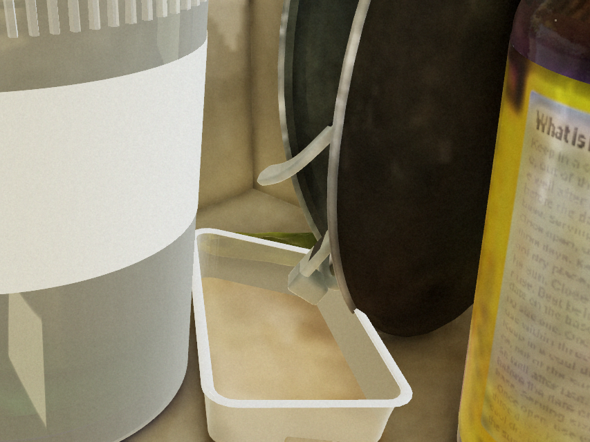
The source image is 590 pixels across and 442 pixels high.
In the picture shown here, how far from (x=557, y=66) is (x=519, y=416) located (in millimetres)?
78

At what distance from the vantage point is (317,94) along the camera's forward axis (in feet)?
0.966

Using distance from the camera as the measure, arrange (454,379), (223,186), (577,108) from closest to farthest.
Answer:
(577,108) < (454,379) < (223,186)

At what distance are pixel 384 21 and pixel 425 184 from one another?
0.138 ft

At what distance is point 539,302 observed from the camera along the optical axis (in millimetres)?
176

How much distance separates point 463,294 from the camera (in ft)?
0.819

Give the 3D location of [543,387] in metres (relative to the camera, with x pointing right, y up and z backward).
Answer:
(0.053, -0.036, -0.181)

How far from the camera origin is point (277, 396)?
244 millimetres

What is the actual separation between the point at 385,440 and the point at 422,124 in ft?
0.294

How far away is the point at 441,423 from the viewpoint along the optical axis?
0.244 m

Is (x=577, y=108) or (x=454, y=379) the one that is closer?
(x=577, y=108)

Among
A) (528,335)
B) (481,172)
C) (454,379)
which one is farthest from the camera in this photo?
(454,379)

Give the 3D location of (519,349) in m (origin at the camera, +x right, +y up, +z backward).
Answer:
(0.049, -0.028, -0.185)

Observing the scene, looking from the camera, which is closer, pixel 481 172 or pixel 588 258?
pixel 588 258

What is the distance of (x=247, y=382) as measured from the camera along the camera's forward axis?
24.8 cm

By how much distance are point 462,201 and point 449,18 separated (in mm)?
48

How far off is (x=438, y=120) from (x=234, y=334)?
0.340 ft

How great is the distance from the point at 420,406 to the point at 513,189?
0.095 m

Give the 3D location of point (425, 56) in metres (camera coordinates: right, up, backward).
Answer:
(0.031, 0.039, -0.201)

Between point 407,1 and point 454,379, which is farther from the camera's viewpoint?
point 454,379

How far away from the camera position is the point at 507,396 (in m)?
0.192

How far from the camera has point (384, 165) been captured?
0.215 meters

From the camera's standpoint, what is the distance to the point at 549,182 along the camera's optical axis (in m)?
0.167
